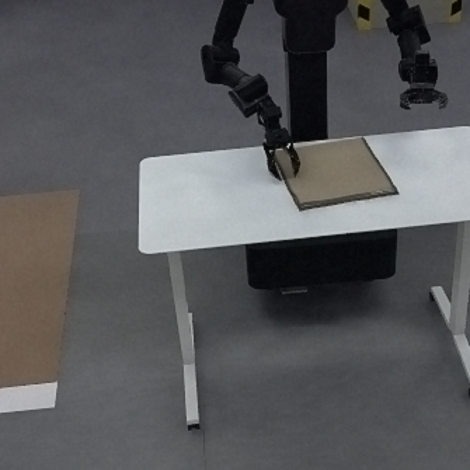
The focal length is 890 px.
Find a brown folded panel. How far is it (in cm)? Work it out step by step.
Position in the image: (321, 181)
Opposite edges: (284, 181), (381, 164)
Size in pixels = √((381 - 284)² + (181 - 164)²) = 98 px
Physical size ≈ 33.5 cm
Depth = focal length × physical size / size in pixels = 890 × 33.5 / 98 = 304.2 cm
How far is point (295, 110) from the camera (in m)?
3.524
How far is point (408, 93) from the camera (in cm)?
299.8
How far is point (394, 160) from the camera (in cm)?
302.6
